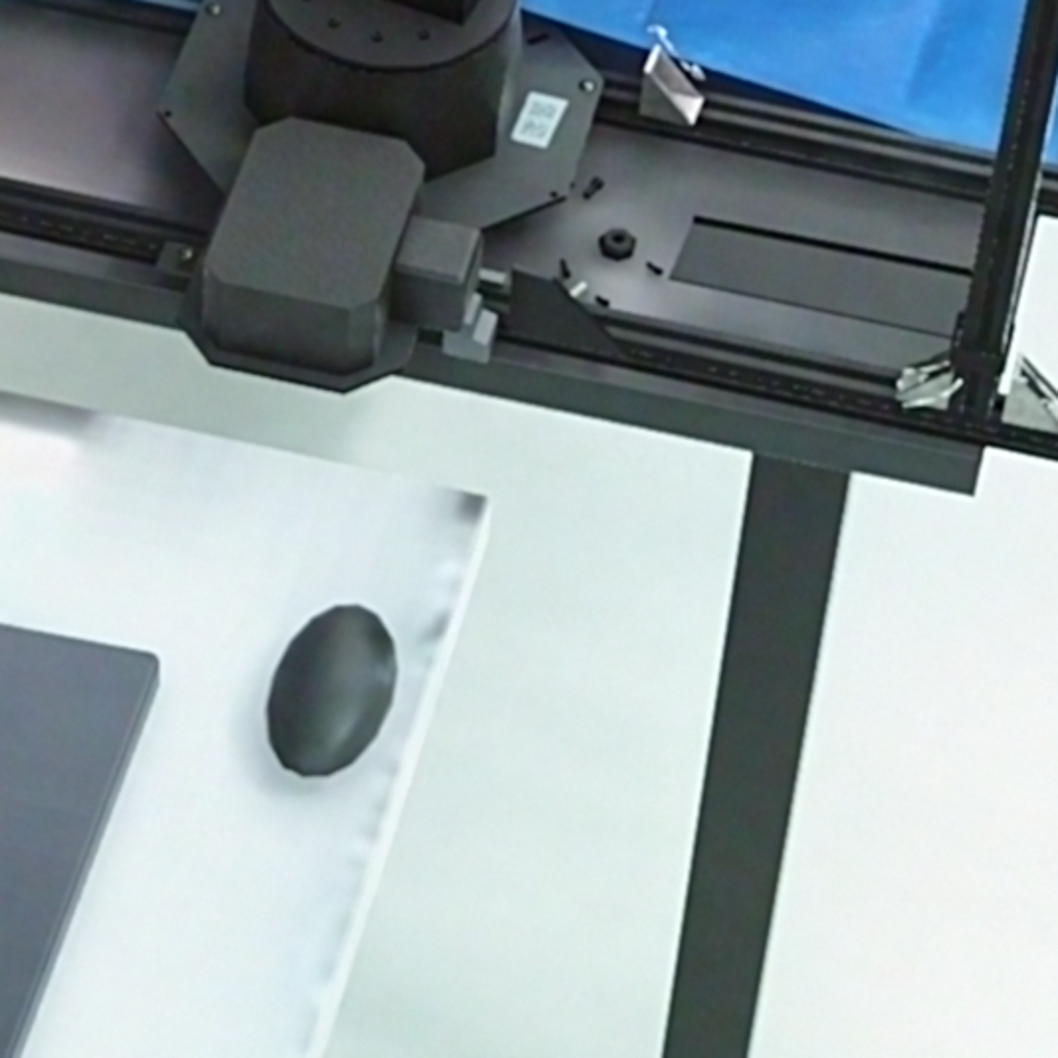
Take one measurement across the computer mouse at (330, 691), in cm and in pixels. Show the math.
Real size ≈ 5.4 cm
Endpoints: (277, 665), (386, 719)
Size in pixels = √((386 − 277)² + (719 − 665)²) = 122 px
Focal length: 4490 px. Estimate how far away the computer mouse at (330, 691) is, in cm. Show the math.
Distance from the camera = focal length × real size / size in pixels = 4490 × 5.4 / 122 = 198.7 cm
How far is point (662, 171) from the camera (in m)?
2.204
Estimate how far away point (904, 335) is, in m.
2.133
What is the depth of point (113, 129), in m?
2.218
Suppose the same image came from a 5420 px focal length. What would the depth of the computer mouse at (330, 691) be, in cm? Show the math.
Distance from the camera = focal length × real size / size in pixels = 5420 × 5.4 / 122 = 239.9 cm
